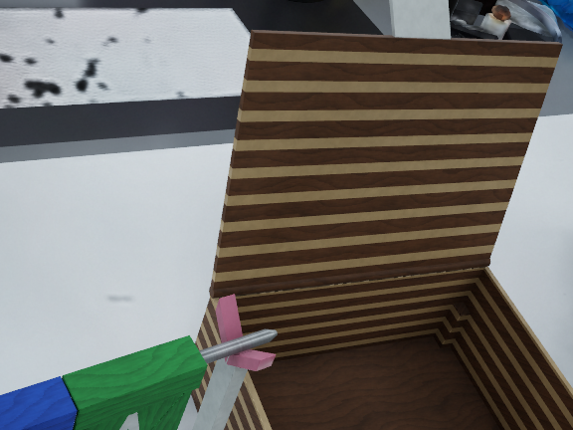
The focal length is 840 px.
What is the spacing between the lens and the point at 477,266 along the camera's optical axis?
0.55 metres

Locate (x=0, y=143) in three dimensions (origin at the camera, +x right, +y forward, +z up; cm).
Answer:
(-59.0, 174.1, 14.7)

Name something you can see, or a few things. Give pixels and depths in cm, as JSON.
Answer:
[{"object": "metal rod", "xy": [223, 349], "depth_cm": 34.5}]

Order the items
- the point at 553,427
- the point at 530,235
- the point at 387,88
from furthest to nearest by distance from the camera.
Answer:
the point at 530,235 → the point at 553,427 → the point at 387,88

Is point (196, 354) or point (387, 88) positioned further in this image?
point (387, 88)

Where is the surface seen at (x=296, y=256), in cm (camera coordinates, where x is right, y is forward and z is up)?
(0.6, 48.0, -2.4)

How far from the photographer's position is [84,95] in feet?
6.36

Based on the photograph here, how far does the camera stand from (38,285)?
0.54m

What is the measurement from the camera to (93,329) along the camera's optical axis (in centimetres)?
52.6

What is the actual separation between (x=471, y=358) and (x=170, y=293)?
209mm

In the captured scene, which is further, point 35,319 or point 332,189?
point 35,319

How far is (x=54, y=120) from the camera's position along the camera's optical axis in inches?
72.51

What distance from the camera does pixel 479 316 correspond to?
0.56 metres

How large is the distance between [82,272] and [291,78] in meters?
0.22

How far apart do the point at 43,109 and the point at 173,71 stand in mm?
380

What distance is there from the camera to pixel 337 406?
527 millimetres

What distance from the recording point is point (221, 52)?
7.346 ft

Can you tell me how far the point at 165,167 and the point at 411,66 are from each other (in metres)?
0.27
